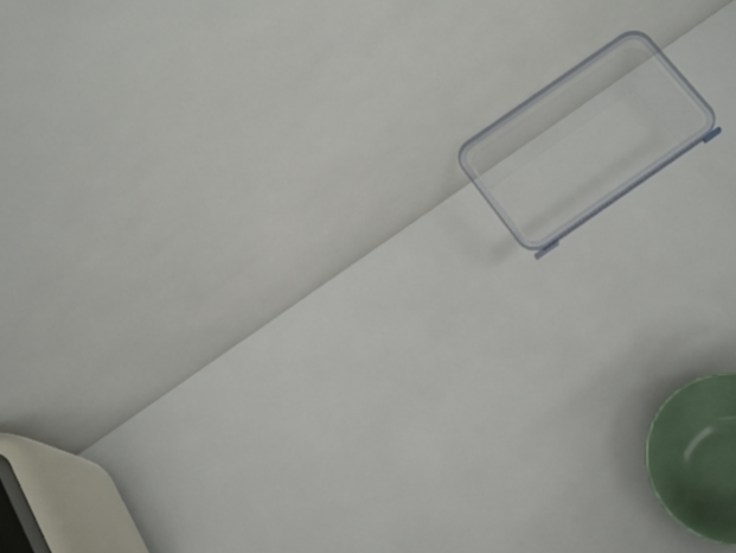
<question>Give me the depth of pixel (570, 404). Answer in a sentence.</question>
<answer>The camera depth at pixel (570, 404) is 94.7 cm.</answer>
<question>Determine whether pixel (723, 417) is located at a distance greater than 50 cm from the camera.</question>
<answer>yes</answer>
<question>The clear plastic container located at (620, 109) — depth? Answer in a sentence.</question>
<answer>From the lens, the clear plastic container located at (620, 109) is about 94.0 cm away.</answer>
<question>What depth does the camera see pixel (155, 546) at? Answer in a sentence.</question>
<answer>Judging by eye, pixel (155, 546) is 98.1 cm from the camera.</answer>
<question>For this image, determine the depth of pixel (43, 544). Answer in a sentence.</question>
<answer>The camera is separated from pixel (43, 544) by 84.1 cm.</answer>
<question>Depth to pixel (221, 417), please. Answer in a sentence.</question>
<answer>From the lens, pixel (221, 417) is about 100.6 cm away.</answer>
